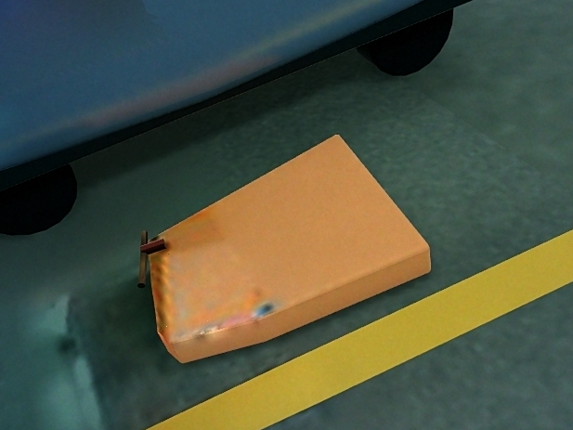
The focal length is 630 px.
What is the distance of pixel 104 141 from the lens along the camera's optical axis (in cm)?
61.6

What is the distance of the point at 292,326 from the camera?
524 millimetres

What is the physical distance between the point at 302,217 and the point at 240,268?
0.252ft

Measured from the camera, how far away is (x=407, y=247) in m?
0.526

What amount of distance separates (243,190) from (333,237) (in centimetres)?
12.0

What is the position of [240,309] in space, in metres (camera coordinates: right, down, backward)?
(-0.038, 0.077, -0.514)

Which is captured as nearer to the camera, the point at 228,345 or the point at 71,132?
the point at 228,345

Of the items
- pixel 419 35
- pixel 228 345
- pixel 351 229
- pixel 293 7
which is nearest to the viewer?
pixel 228 345

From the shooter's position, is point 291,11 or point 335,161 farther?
point 335,161

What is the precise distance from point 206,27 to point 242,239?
7.60 inches

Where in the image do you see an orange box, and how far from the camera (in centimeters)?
(229, 266), 55.3 centimeters

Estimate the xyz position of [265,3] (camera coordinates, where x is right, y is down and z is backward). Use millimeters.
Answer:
(-20, -194, -576)

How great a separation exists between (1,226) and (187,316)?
0.284 metres

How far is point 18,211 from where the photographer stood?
2.211 feet

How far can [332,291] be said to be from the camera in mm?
515

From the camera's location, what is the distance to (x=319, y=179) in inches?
24.18

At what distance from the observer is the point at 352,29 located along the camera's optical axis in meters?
0.640

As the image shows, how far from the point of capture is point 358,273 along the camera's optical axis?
517 mm
